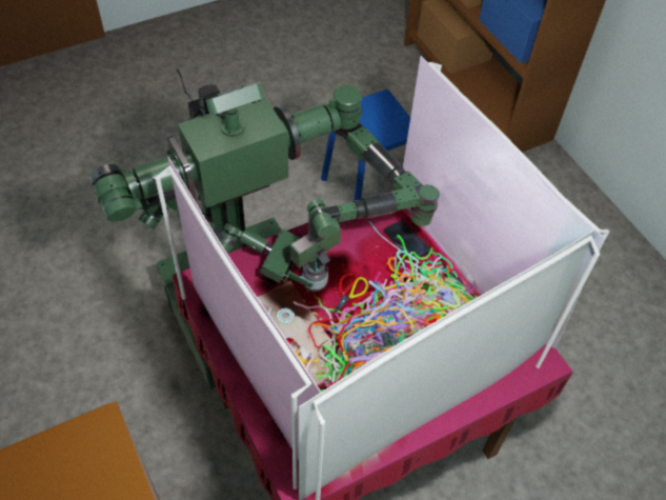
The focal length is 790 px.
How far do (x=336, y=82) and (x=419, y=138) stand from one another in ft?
6.059

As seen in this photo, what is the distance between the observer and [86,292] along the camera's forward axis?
3287 mm

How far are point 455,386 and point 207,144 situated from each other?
949mm

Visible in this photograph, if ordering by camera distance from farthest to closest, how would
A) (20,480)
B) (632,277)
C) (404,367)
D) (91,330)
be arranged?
(632,277) → (91,330) → (20,480) → (404,367)

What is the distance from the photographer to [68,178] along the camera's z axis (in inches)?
143.50

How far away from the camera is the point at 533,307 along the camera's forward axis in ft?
6.581

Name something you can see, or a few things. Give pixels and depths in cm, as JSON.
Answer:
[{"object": "scissors", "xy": [345, 298], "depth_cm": 243.0}]

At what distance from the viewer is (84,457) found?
2001 millimetres

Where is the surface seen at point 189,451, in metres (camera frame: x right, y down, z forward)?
(-0.528, 0.741, 2.900)

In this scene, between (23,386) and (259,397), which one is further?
(23,386)

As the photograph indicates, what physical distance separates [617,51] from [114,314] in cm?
236.0

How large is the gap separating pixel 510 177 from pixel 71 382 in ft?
6.273

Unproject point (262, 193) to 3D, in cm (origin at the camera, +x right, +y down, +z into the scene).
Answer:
(-32.6, -26.3, 363.3)

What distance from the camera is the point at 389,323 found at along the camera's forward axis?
7.435 feet

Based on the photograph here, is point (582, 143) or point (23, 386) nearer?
point (23, 386)

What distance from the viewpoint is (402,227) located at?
8.505ft

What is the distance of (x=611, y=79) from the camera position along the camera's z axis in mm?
3384

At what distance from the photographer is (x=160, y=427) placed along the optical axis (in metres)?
2.948
